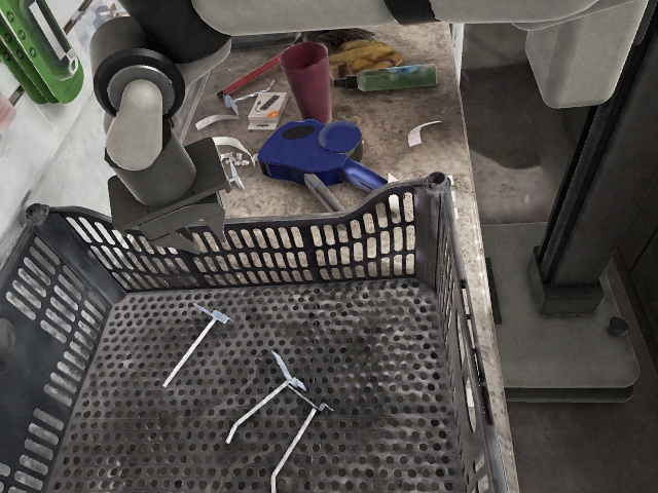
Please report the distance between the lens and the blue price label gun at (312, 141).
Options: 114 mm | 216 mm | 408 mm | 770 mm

770 mm

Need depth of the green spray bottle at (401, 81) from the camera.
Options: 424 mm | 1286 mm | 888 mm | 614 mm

888 mm

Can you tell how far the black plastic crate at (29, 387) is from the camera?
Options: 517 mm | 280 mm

517 mm

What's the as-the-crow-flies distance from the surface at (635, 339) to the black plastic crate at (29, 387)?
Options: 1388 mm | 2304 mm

1388 mm

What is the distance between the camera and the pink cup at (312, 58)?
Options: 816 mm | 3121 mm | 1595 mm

816 mm

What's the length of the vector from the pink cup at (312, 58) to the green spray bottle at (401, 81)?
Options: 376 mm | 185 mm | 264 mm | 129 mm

185 mm

